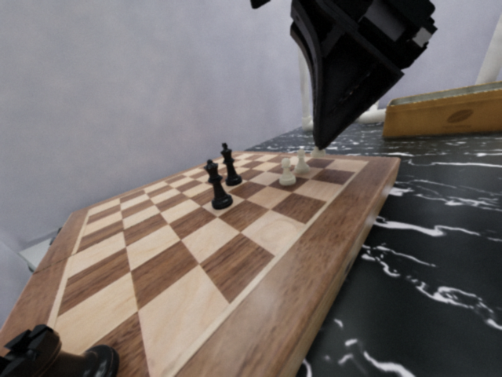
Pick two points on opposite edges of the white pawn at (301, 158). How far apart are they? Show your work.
True size ≈ 2.5 cm
Endpoints: (301, 149), (301, 173)
Apparent size = 173 − 149 = 24 px
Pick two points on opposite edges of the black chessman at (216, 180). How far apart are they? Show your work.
True size ≈ 4.2 cm
Endpoints: (211, 159), (223, 208)
Apparent size = √((223 − 211)² + (208 − 159)²) = 50 px
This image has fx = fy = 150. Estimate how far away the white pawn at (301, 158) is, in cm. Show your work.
Distance = focal length × true size ÷ apparent size = 150 × 2.5 ÷ 24 = 15.6 cm
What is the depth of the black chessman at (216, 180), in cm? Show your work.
Distance = focal length × true size ÷ apparent size = 150 × 4.2 ÷ 50 = 12.6 cm
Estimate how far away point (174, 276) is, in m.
0.080
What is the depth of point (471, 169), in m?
0.158
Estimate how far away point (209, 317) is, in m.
0.061
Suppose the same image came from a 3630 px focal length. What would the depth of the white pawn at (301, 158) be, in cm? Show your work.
Distance = focal length × true size ÷ apparent size = 3630 × 2.5 ÷ 24 = 378.1 cm
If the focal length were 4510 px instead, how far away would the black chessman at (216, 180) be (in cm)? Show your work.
Distance = focal length × true size ÷ apparent size = 4510 × 4.2 ÷ 50 = 378.8 cm
